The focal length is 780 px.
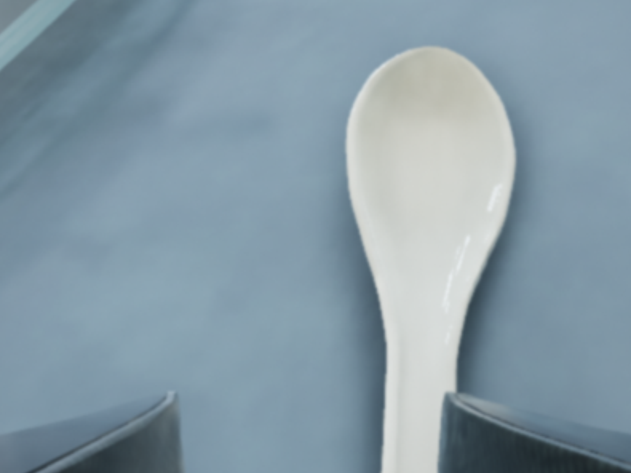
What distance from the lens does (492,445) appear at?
7.1 cm

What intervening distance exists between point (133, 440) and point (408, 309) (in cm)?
11.7

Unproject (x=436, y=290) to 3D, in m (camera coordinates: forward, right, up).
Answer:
(0.179, 0.028, -0.012)

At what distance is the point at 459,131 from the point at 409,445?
91 mm

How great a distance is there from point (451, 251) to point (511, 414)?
4.38 inches

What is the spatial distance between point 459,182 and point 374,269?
0.042 metres

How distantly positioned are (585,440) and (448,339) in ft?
0.346

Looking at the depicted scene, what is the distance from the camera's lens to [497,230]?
0.185 meters

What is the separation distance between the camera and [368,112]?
0.199m

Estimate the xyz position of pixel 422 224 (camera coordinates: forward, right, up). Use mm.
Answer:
(195, 26, 3)

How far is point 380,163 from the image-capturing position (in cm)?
19.9

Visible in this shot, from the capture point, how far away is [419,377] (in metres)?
0.161

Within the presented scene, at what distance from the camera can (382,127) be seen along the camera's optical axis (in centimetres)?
20.3

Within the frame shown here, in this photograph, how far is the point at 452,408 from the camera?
8.6 cm

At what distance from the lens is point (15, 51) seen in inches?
9.48

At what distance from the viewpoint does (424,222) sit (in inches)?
7.68

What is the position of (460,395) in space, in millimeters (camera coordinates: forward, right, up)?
(94, 17, -19)
